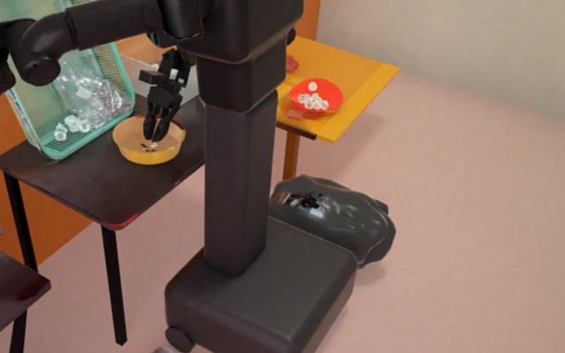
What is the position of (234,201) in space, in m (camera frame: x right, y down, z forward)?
(-0.130, 0.069, 1.722)

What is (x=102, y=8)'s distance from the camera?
1195 millimetres

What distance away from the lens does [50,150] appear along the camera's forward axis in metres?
1.780

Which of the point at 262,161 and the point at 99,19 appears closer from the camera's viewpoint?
the point at 99,19

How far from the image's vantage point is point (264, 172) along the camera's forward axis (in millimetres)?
1768

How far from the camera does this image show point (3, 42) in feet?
4.033

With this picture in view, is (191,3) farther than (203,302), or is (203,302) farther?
(203,302)

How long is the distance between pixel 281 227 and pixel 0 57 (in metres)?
1.091

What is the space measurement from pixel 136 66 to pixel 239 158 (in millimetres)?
585

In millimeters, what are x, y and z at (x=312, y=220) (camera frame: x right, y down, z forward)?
(103, 149, 2164)

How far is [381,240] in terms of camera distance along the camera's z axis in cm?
214.4

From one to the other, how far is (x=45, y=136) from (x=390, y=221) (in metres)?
1.161

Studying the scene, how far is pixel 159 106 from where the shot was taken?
1800 millimetres

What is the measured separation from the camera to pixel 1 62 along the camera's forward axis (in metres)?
1.224

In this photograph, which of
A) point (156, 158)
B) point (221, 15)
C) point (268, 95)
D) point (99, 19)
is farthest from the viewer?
point (156, 158)

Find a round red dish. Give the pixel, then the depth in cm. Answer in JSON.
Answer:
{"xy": [323, 84], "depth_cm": 262.3}

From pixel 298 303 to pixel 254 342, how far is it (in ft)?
0.566

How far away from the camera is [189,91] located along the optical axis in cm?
203.8
